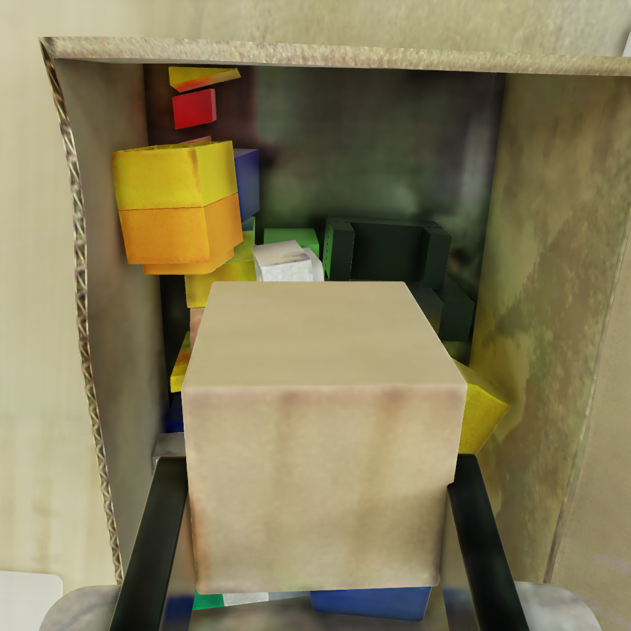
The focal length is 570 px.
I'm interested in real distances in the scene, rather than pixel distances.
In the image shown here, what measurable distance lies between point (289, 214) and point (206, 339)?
0.162 meters

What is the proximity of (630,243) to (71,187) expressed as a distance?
0.510 feet

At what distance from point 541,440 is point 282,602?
0.138 m

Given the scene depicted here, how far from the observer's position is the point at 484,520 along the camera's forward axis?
0.097 metres

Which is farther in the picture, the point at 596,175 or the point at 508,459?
the point at 508,459

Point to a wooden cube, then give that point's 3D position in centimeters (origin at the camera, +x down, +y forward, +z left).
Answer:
[358,455], at (2.4, 10.0, -0.7)

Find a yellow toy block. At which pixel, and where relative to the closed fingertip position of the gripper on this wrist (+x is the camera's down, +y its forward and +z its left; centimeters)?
[207,76], offset (-12.5, 10.3, 4.2)

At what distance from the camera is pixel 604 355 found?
0.178m

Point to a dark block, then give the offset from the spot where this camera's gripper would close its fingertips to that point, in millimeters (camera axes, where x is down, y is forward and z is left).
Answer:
(447, 312), offset (-35, 122, -54)

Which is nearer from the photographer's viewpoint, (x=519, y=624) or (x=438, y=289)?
(x=519, y=624)

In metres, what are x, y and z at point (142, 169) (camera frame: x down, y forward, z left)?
(-0.046, 0.183, 0.055)

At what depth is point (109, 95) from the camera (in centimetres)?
18.4

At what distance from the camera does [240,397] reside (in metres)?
0.094

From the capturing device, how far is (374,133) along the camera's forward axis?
25.2 centimetres

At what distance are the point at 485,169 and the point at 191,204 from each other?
144 mm

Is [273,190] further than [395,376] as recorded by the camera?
Yes

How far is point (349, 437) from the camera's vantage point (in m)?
0.098

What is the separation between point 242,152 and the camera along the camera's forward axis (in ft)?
0.762

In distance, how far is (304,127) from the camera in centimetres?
24.9

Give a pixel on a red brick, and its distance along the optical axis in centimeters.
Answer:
(195, 109), 22.4 centimeters

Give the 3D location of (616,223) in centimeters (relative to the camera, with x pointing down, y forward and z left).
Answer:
(-2.7, 17.1, -9.0)
